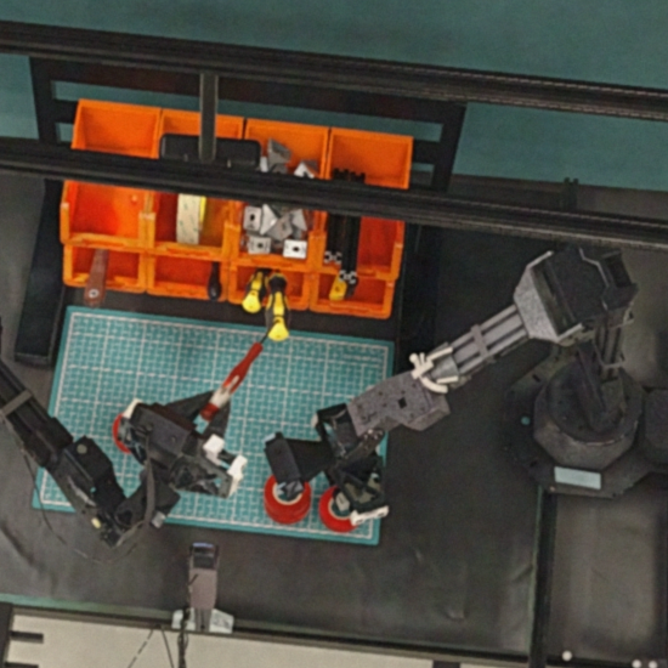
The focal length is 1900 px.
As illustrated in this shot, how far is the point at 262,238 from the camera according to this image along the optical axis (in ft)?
7.738

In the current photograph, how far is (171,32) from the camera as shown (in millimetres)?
2521

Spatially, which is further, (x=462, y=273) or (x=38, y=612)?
(x=462, y=273)

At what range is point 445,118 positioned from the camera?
7.670 ft

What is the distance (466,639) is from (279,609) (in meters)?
0.240

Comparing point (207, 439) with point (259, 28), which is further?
point (259, 28)

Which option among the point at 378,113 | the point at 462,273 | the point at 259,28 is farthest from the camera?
the point at 462,273

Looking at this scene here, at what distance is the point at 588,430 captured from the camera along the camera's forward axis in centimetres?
245.0

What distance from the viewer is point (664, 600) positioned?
245.7cm

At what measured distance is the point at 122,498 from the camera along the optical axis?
6.891 ft

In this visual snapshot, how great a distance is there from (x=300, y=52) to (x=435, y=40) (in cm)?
94.9

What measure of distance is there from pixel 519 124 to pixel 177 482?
78.4 cm

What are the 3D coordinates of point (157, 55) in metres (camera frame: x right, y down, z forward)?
(-0.145, -0.228, 1.560)

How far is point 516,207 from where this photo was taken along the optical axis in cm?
151.3

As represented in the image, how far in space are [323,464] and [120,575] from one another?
0.315 meters

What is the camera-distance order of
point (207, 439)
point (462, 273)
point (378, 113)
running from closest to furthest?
point (207, 439)
point (378, 113)
point (462, 273)

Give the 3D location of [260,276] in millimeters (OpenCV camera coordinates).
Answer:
(-94, -74, 2435)

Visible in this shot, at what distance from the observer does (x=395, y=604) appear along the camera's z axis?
95.52 inches

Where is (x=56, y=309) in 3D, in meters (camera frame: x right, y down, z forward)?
(-0.375, -0.034, 2.566)

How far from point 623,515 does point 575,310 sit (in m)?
0.480

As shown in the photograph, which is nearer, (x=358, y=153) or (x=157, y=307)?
(x=358, y=153)

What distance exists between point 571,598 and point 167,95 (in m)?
0.880

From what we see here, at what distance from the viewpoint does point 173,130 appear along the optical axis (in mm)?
2406
